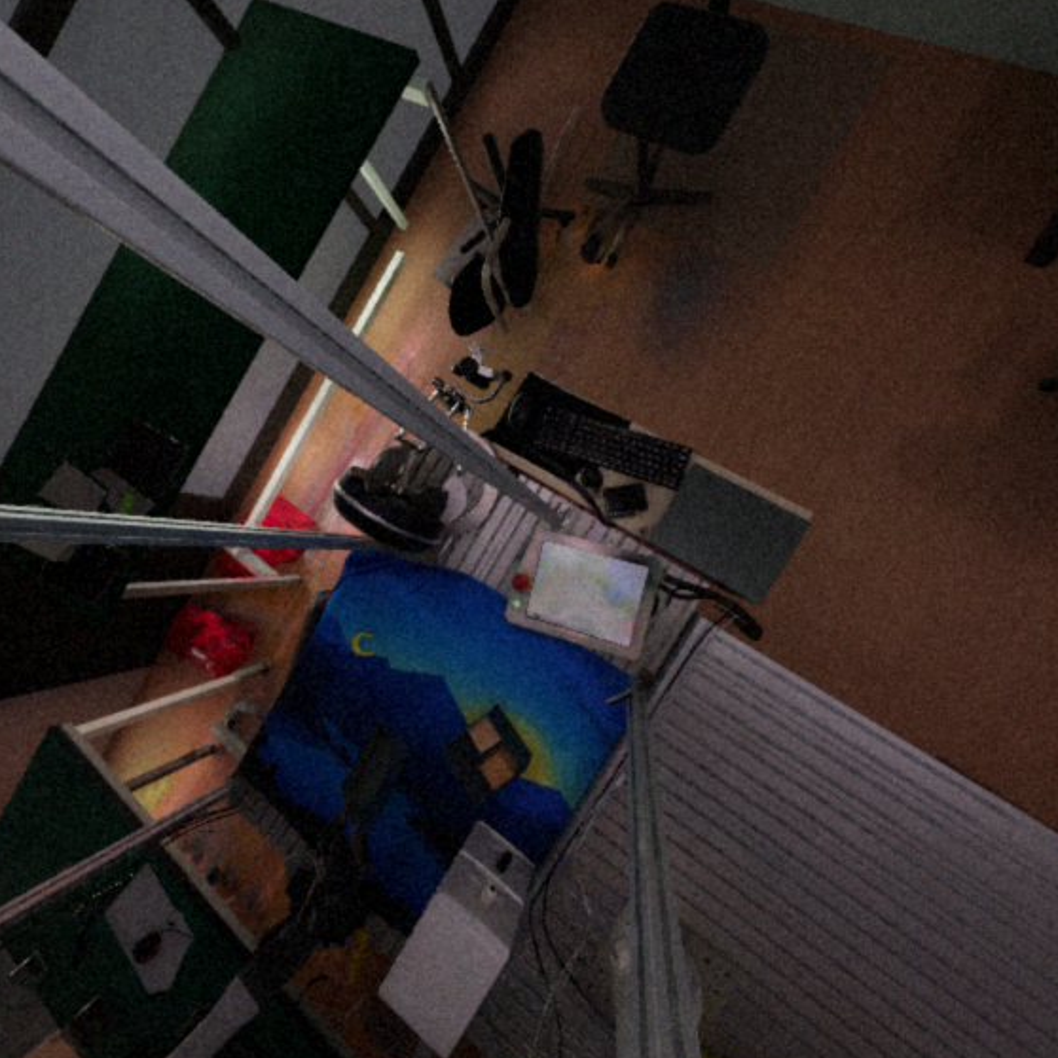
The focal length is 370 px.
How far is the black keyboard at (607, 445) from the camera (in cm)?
88.7
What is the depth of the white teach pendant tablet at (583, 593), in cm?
82.0
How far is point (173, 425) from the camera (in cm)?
114.0
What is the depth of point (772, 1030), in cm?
70.0
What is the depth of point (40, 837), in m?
1.149
